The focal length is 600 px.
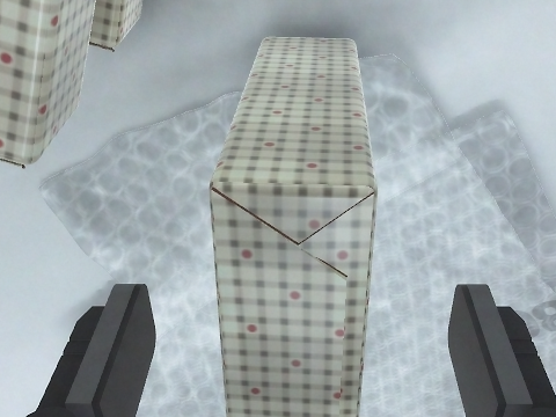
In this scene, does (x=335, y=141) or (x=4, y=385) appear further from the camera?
(x=4, y=385)

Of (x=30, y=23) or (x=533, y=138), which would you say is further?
(x=533, y=138)

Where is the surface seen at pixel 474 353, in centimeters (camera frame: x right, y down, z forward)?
(4.3, 3.2, 12.9)

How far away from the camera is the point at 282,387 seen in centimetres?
13.1

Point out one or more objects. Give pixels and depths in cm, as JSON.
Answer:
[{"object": "beige plaid box", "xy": [286, 292], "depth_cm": 11.8}]

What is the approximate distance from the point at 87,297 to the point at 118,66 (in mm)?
109

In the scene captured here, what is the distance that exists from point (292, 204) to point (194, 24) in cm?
11.2

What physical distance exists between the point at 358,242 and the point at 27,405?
10.22 inches

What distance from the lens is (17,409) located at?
31.2cm

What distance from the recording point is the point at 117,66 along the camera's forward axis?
0.208m

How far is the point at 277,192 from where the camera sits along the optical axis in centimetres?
10.8

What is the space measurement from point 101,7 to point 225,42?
0.047 m

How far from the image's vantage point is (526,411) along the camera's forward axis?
110mm

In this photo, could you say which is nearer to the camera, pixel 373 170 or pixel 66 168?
pixel 373 170

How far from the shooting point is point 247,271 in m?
0.117

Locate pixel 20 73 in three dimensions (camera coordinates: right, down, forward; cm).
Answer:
(-4.7, -2.4, 11.2)

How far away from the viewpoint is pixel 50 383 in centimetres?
12.6

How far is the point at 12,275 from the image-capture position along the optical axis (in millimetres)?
262
